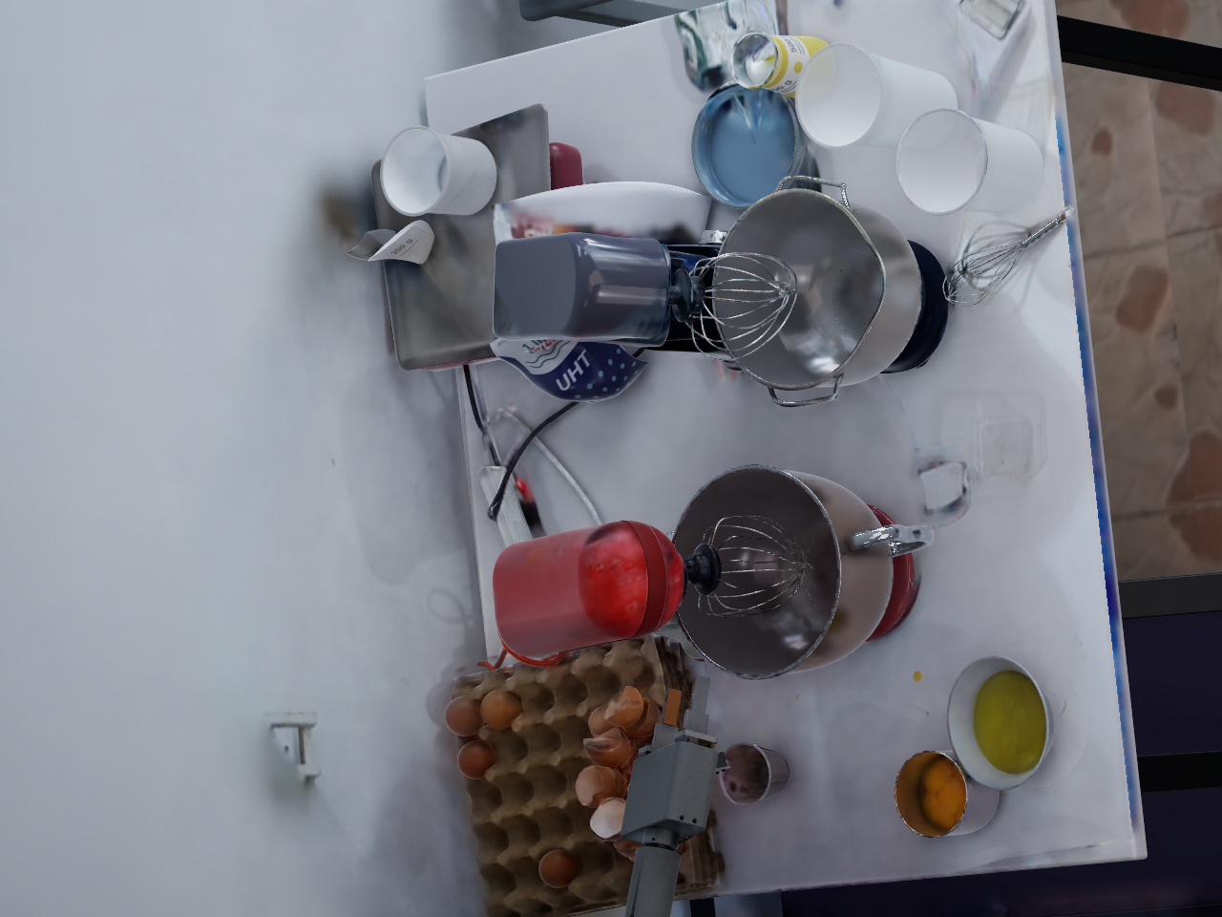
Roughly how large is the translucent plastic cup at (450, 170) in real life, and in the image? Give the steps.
Real size ≈ 13.2 cm
Edges: (379, 170), (496, 170)
Size in pixels = 496 - 379 = 117 px
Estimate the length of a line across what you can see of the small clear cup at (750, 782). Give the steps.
Real size ≈ 6.9 cm
Edges: (743, 807), (762, 747)
Size in pixels = √((762 - 743)² + (807 - 747)²) = 63 px
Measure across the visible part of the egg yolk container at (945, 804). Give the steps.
Real size ≈ 10.4 cm
Edges: (903, 764), (976, 830)
Size in pixels = √((976 - 903)² + (830 - 764)²) = 98 px
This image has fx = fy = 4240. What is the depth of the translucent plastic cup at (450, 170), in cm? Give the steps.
Depth = focal length × real size / size in pixels = 4240 × 13.2 / 117 = 478.4 cm
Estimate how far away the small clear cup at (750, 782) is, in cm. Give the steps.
Depth = focal length × real size / size in pixels = 4240 × 6.9 / 63 = 464.4 cm
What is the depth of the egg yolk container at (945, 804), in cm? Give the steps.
Depth = focal length × real size / size in pixels = 4240 × 10.4 / 98 = 450.0 cm
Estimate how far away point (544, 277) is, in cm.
441.6
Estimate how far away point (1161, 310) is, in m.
5.292
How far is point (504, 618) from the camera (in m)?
4.540
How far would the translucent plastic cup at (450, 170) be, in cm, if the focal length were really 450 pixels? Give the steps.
Depth = focal length × real size / size in pixels = 450 × 13.2 / 117 = 50.8 cm
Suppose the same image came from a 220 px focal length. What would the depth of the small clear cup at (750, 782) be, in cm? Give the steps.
Depth = focal length × real size / size in pixels = 220 × 6.9 / 63 = 24.1 cm
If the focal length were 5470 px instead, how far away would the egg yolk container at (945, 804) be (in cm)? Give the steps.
Depth = focal length × real size / size in pixels = 5470 × 10.4 / 98 = 580.5 cm
